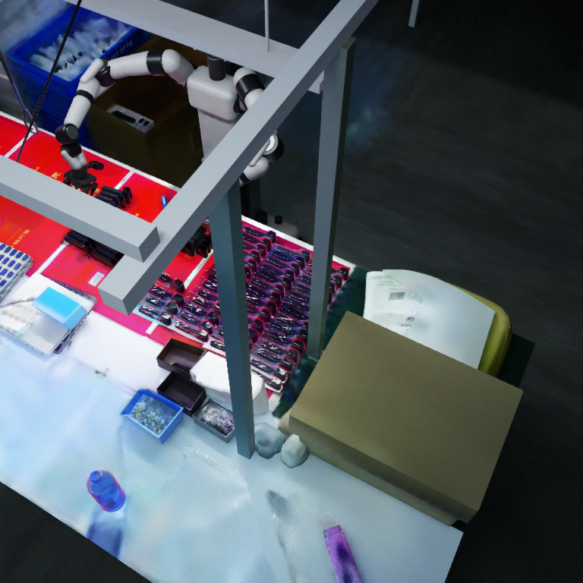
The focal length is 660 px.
Operator: For the blue box at pixel (58, 307) and the carton at pixel (400, 443), whose distance to the camera is larger?
Options: the carton | the blue box
Robot: the blue box
Operator: Now find how far the blue box at pixel (58, 307) is from the carton at pixel (400, 443).
Options: 1.25m | 2.27m
Robot: 1.25m
Operator: Pixel (140, 163) is how far from the water bottle at pixel (96, 486)?
Options: 2.92m | 2.01m | 6.21m | 4.26m
Robot: 2.01m
Operator: What's the z-distance of the water bottle at pixel (96, 486) from the camera?
Options: 1.79m | 0.89m
Robot: 1.79m
Operator: Hey, which is nearer the camera, pixel (392, 482) or pixel (167, 242)?
Options: pixel (392, 482) | pixel (167, 242)
Robot: pixel (167, 242)
Operator: Depth of pixel (140, 163) from the viewer?
Options: 0.77m | 0.37m | 3.38m | 1.62m
Robot: 3.38m
